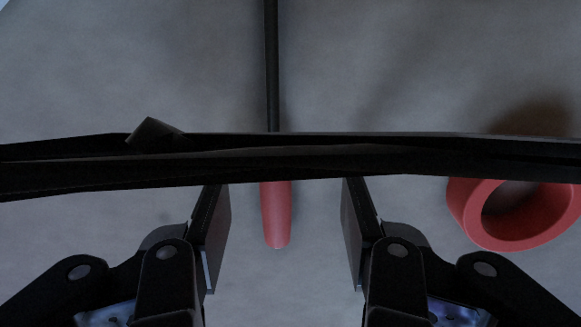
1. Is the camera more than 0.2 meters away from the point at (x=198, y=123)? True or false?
False
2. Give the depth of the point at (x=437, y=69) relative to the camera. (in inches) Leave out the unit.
4.7
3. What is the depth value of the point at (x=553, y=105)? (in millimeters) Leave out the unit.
127
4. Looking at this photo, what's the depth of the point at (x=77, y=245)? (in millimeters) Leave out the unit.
159
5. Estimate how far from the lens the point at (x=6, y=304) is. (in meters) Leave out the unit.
0.066
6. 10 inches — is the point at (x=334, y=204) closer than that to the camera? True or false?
True
